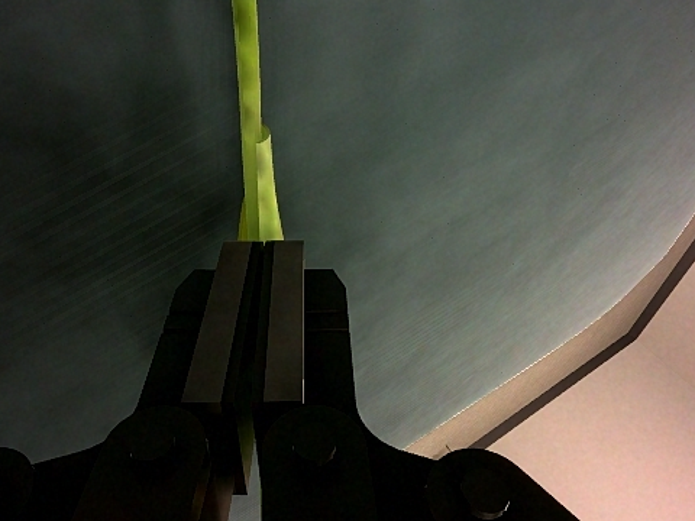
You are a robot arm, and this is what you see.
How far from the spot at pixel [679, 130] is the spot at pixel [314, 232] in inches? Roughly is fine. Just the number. 7
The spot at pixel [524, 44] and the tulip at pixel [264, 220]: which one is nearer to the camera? tulip at pixel [264, 220]
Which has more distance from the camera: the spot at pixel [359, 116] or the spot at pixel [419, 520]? spot at pixel [359, 116]
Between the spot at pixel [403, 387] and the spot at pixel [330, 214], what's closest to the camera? spot at pixel [330, 214]
